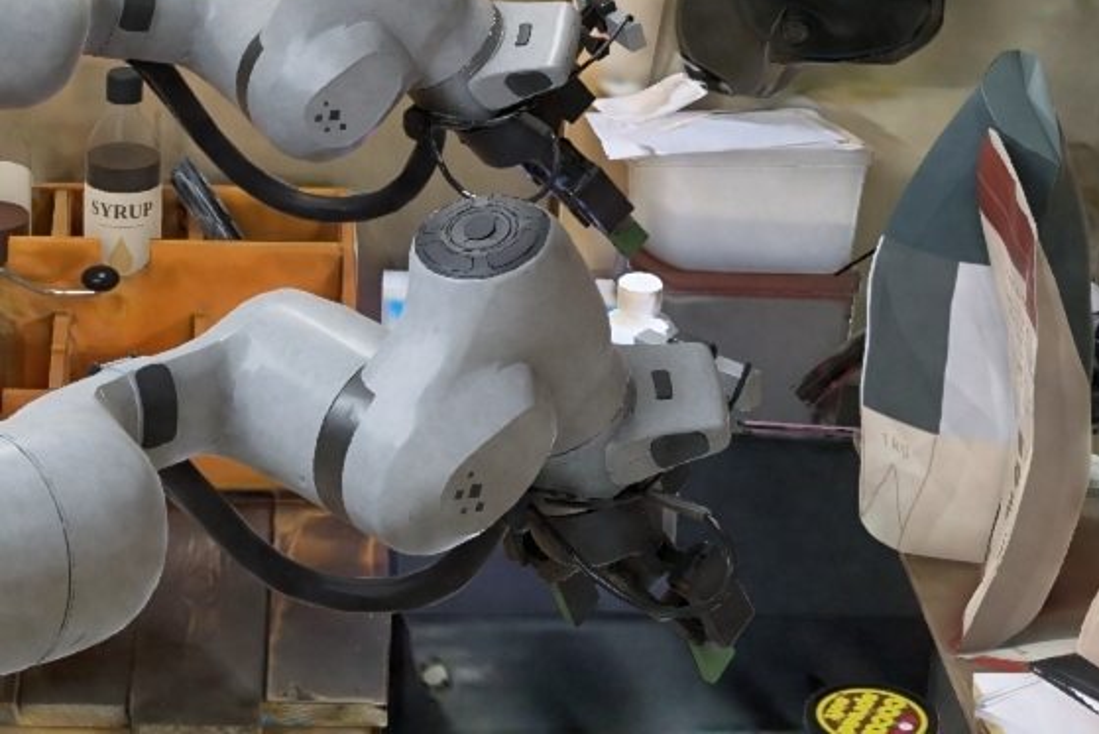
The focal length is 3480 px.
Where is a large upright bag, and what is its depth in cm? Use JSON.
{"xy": [1039, 498], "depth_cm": 189.1}
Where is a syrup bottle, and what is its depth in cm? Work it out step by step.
Pixel: (126, 193)
Edges: (122, 104), (122, 273)
Size in pixels = 273 - 104 = 169 px
Real size: about 13.6 cm
Depth = focal length * real size / size in pixels = 3480 * 13.6 / 169 = 280.0 cm
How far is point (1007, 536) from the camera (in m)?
1.913
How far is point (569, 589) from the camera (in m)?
1.972
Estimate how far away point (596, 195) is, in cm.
246.4
